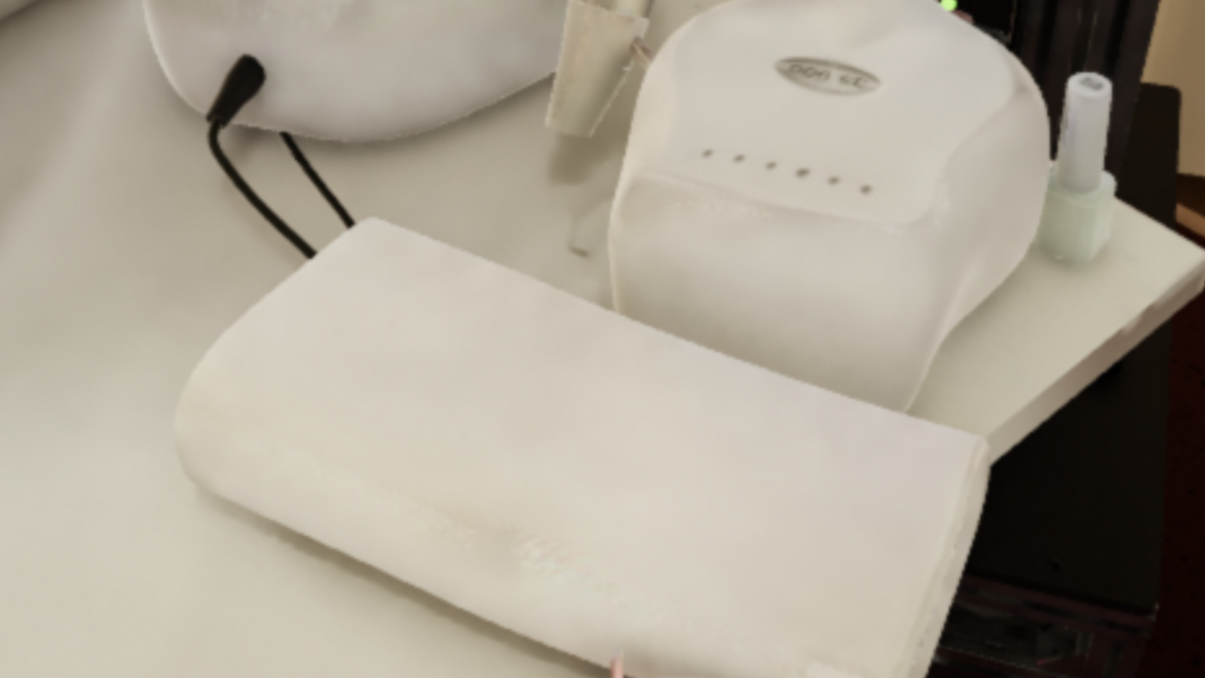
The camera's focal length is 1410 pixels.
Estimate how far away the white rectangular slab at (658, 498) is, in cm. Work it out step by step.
Real size ~ 21.1 cm
Opposite edges: (229, 328), (946, 613)
Apparent size = sqrt((946 - 229)**2 + (613 - 328)**2) = 772 px
Depth = focal length * real size / apparent size = 1410 * 21.1 / 772 = 38.5 cm
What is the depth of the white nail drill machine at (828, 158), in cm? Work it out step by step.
Real size ~ 16.8 cm
Opposite edges: (558, 69), (1036, 228)
Apparent size = sqrt((1036 - 558)**2 + (228 - 69)**2) = 504 px
Depth = focal length * real size / apparent size = 1410 * 16.8 / 504 = 47.0 cm
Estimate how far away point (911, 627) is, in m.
0.332
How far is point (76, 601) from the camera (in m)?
0.403
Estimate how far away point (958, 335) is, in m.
0.468
